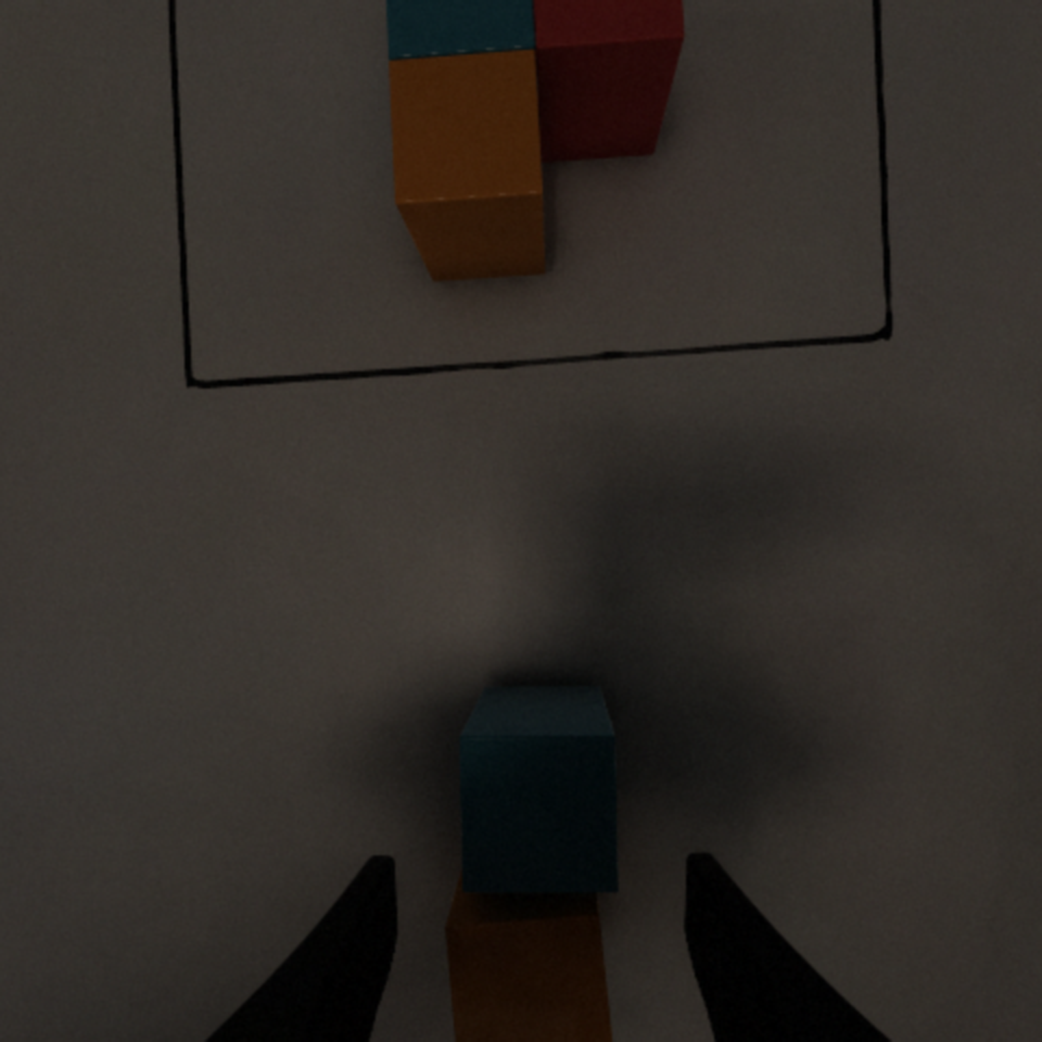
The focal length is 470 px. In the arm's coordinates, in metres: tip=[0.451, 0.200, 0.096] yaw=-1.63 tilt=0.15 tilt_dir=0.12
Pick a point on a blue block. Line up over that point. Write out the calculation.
Blue block: at (532, 767)
Spot straight below the gripper: (543, 865)
Error right in the picture ≈ -0.002 m
Error up in the picture ≈ 0.025 m
Picture right, in the arm's axes = (cos(yaw), sin(yaw)) = (cos(-1.63), sin(-1.63)) = (-0.059, -0.998)
Picture up, in the arm's axes = (-sin(yaw), cos(yaw)) = (0.998, -0.059)
Move = error right · picture right + error up · picture up = -0.002 · (-0.059, -0.998) + 0.025 · (0.998, -0.059) = (0.025, 0.001) m
Target = tip + move = (0.451, 0.200) + (0.025, 0.001) = (0.476, 0.201) m
Distance to move = √(0.025² + 0.001²) = 0.025 m
Lined up before the move (within 0.02 m)? 0.025 ≥ 0.02, so no
